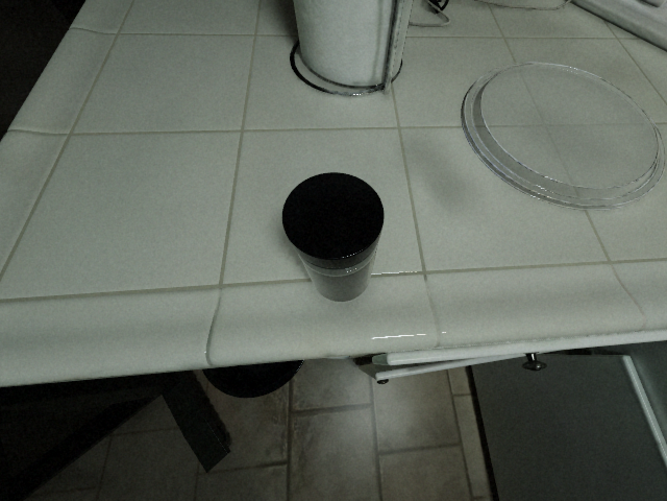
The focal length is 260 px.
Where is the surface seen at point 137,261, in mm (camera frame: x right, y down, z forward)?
(-143, 8, 210)

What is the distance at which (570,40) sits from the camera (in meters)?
0.302

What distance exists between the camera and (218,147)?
25.1 cm

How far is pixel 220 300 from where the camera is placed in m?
0.195

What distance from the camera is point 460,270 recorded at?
19.3cm

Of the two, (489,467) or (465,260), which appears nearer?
(465,260)

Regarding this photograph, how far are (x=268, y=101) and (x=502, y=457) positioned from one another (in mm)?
1088

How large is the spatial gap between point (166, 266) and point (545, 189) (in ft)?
1.043

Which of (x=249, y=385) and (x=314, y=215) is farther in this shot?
(x=249, y=385)

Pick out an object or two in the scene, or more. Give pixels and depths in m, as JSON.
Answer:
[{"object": "clear round disc", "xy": [581, 157], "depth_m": 0.214}, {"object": "paper towel stand", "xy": [396, 10], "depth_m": 0.205}]

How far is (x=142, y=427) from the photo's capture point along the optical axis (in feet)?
3.237

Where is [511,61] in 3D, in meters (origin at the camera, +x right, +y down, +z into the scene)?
(0.215, -0.226, 0.289)

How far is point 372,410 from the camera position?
0.949 m

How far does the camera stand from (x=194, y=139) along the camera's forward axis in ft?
0.841

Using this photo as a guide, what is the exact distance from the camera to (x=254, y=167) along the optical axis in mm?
240

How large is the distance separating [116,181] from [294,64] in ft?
0.687

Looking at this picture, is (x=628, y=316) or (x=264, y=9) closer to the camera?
(x=628, y=316)

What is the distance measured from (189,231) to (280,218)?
0.071 meters
